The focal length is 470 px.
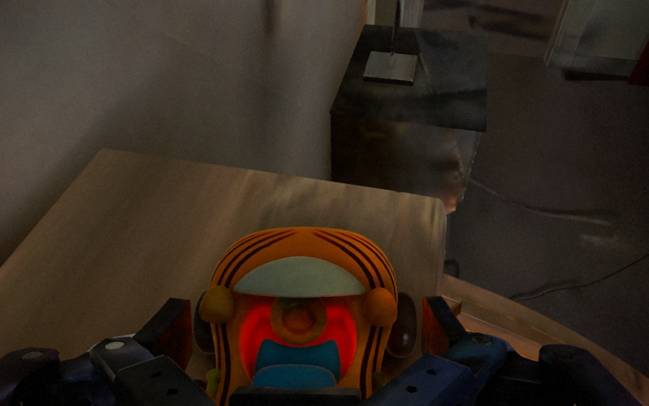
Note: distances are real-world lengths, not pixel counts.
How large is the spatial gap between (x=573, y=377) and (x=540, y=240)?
1.835 metres

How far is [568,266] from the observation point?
5.553 ft

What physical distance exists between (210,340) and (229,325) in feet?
0.120

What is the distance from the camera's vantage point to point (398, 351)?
0.203 meters

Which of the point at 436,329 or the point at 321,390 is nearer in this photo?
the point at 321,390

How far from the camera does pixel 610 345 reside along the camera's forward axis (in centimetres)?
148.5

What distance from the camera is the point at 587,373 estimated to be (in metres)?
0.109

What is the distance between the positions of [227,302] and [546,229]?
1.868m

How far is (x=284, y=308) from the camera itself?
174 mm

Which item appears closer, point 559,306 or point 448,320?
point 448,320

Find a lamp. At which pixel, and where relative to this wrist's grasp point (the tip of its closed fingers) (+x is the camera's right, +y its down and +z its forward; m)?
(397, 63), offset (0.213, -0.435, 1.149)

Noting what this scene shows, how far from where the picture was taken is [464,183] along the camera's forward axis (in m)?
1.351

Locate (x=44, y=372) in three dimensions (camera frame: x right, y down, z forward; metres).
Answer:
(-0.068, 0.041, 0.115)

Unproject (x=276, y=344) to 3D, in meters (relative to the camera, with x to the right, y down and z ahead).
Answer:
(-0.018, 0.053, 0.177)

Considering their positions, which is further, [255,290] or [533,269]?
[533,269]

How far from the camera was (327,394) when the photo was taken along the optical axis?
0.107 meters

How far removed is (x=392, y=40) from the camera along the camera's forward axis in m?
1.261

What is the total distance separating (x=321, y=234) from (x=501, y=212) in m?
1.815
